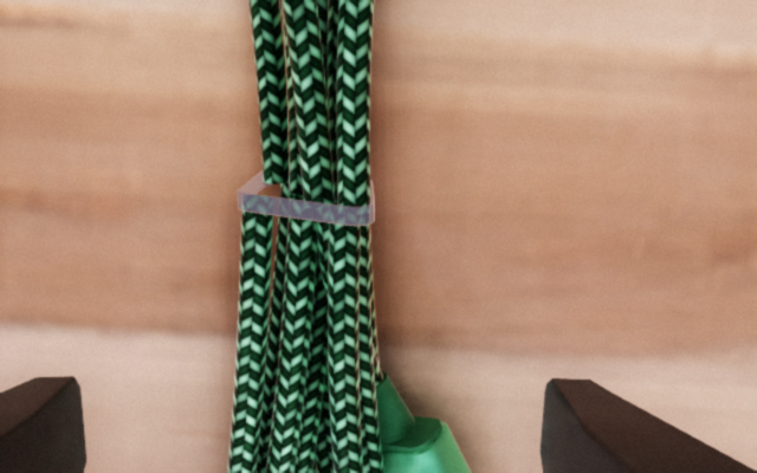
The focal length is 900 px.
### Distance between end-effector fingertips and the surface at column 27, row 205?
A) 0.08 metres
B) 0.06 metres
B)

### Is the surface at column 369, row 446 inside 0.04 metres of the manipulator's finger tips?
A) No
B) Yes
B)

### how far is the surface at column 354, row 459 away from the gripper tips
Answer in metres. Roughly is fine.
0.02 metres

